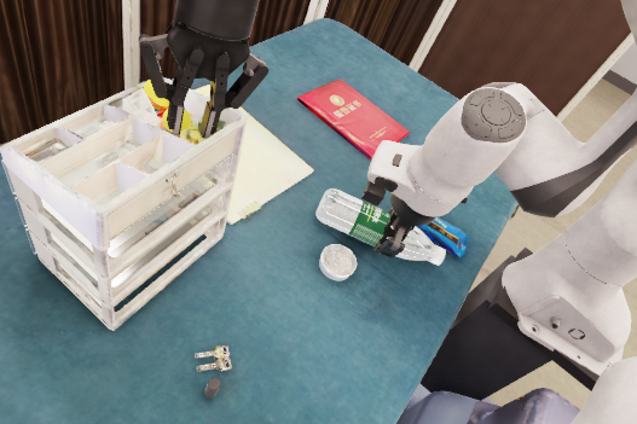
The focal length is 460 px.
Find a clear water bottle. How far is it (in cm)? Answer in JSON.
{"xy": [342, 218], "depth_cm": 75.3}
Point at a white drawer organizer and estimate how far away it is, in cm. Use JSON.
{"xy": [103, 250], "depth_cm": 44.7}
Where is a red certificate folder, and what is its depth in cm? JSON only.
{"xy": [374, 126], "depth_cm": 100.7}
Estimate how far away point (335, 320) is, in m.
0.678
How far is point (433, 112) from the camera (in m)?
1.131
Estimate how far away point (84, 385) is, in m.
0.529
